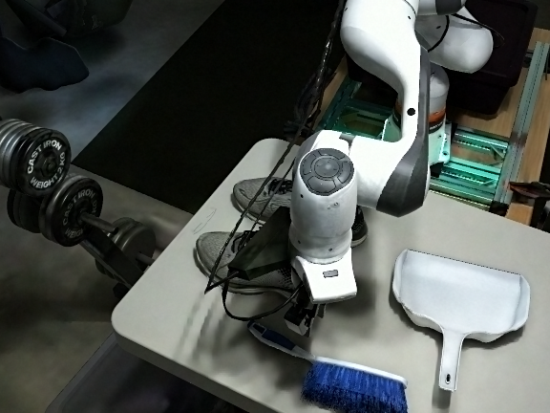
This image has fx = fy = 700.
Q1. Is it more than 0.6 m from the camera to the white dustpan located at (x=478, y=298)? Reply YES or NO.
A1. YES

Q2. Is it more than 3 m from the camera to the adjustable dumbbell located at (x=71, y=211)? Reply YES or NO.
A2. NO

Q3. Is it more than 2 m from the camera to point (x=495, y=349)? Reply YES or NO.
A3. NO

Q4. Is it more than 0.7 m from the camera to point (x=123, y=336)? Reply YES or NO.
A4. YES

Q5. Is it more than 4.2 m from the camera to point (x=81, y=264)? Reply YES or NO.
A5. NO

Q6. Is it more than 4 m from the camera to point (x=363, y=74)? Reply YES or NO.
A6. NO

